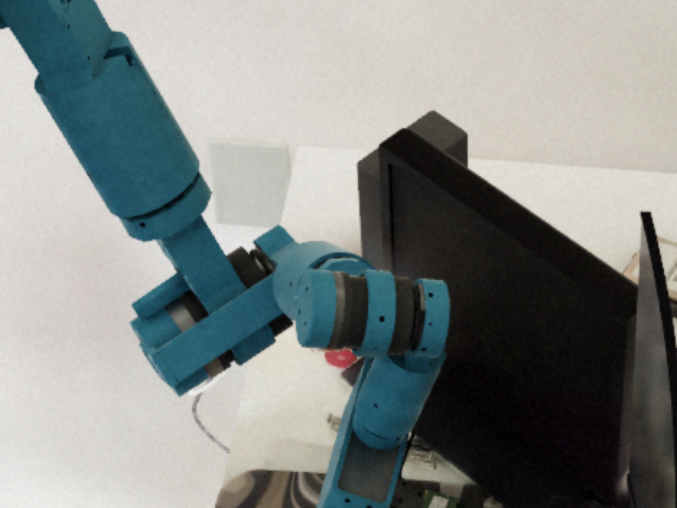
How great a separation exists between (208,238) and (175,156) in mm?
83

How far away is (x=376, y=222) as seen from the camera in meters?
2.338

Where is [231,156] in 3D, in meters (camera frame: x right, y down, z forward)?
(-0.103, -0.094, 2.610)

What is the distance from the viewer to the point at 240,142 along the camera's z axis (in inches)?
102.27

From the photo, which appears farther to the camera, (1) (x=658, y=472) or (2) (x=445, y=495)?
(2) (x=445, y=495)

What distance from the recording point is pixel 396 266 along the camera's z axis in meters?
2.319

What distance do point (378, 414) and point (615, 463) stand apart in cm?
29.3

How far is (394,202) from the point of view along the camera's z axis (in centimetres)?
226.1

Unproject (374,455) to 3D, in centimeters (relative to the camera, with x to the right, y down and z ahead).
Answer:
(2.7, 15.2, 203.7)

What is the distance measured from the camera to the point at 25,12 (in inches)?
79.91

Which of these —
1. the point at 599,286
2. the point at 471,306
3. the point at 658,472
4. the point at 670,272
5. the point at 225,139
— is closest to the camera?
the point at 658,472

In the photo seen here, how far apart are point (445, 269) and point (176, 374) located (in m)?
0.255

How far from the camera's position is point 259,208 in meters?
2.658

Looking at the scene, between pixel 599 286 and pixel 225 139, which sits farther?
pixel 225 139

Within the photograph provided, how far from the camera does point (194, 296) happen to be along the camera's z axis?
2.185 m

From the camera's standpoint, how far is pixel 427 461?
90.62 inches

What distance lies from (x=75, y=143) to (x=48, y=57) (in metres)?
0.075
